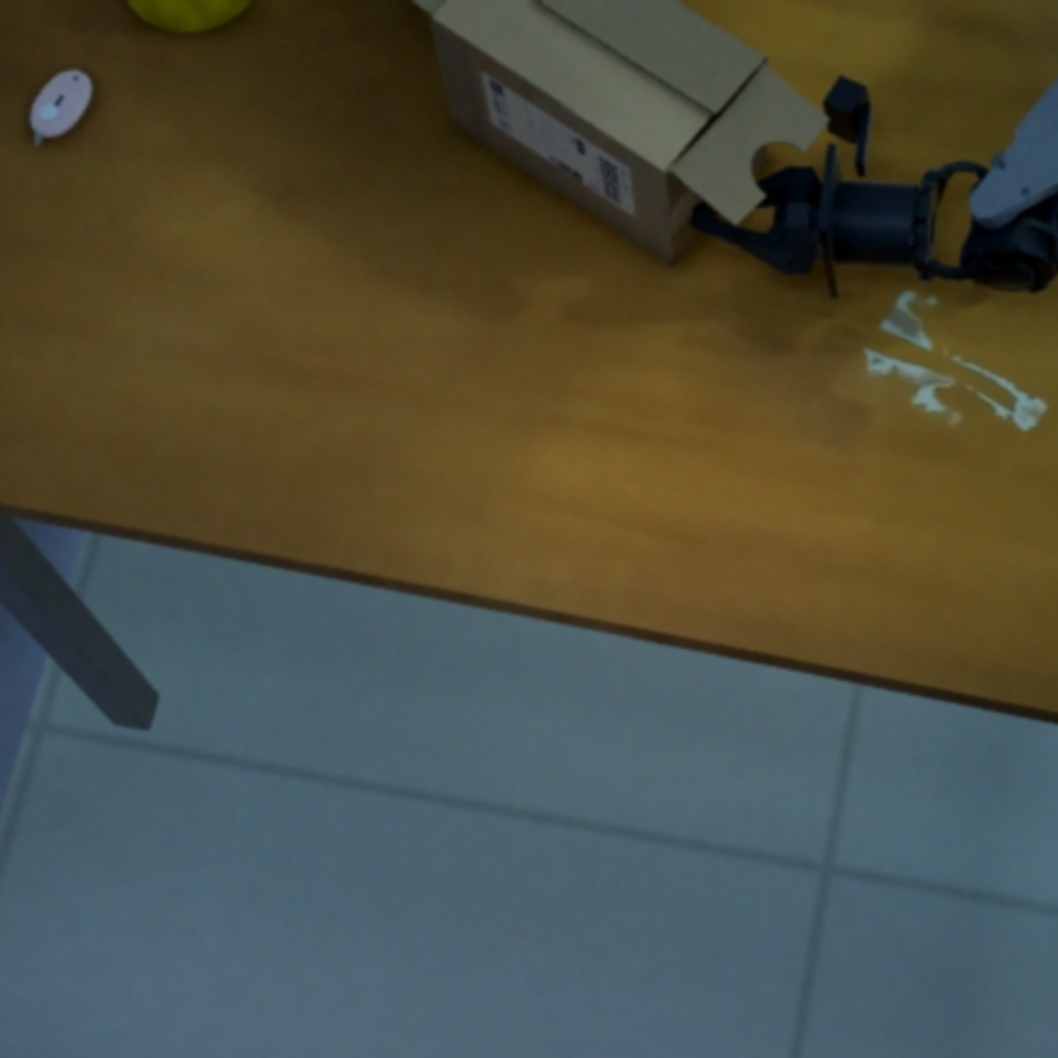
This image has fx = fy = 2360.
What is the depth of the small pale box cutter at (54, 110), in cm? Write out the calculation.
Actual span ≈ 6.0 cm
Edges: (34, 136), (84, 73)
Span in the image = √((84 − 34)² + (136 − 73)²) = 80 px
Distance from the camera = focal length × actual span / span in the image = 2360 × 6.0 / 80 = 177.0 cm
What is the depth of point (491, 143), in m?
1.716
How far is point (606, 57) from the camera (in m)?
1.590
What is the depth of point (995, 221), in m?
1.561
